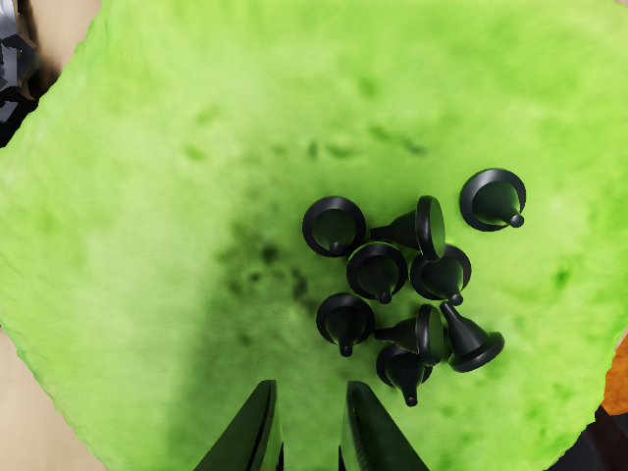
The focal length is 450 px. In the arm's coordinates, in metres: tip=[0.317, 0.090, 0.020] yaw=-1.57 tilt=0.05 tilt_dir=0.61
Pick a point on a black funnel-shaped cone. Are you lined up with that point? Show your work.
Black funnel-shaped cone: pixel (352, 322)
Going straight down, the gripper lands at: (313, 324)
Error right in the picture ≈ 0.010 m
Error up in the picture ≈ 0.006 m
Picture right, in the arm's axes = (cos(yaw), sin(yaw)) = (cos(-1.57), sin(-1.57)) = (0.001, -1.000)
Picture up, in the arm's axes = (-sin(yaw), cos(yaw)) = (1.000, 0.001)
Move = error right × picture right + error up × picture up = 0.010 × (0.001, -1.000) + 0.006 × (1.000, 0.001) = (0.006, -0.010) m
New position = tip + move = (0.317, 0.090) + (0.006, -0.010) = (0.323, 0.080) m
Length of the move = √(0.006² + (-0.010)²) = 0.012 m
Lined up (within 0.02 m)? 0.012 < 0.02, so yes
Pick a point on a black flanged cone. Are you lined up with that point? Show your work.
Black flanged cone: pixel (490, 203)
Going straight down, the gripper lands at: (313, 324)
Error right in the picture ≈ 0.040 m
Error up in the picture ≈ 0.038 m
Picture right, in the arm's axes = (cos(yaw), sin(yaw)) = (cos(-1.57), sin(-1.57)) = (0.001, -1.000)
Picture up, in the arm's axes = (-sin(yaw), cos(yaw)) = (1.000, 0.001)
Move = error right × picture right + error up × picture up = 0.040 × (0.001, -1.000) + 0.038 × (1.000, 0.001) = (0.038, -0.040) m
New position = tip + move = (0.317, 0.090) + (0.038, -0.040) = (0.355, 0.050) m
Length of the move = √(0.038² + (-0.040)²) = 0.055 m
Lined up (within 0.02 m)? 0.055 ≥ 0.02, so no
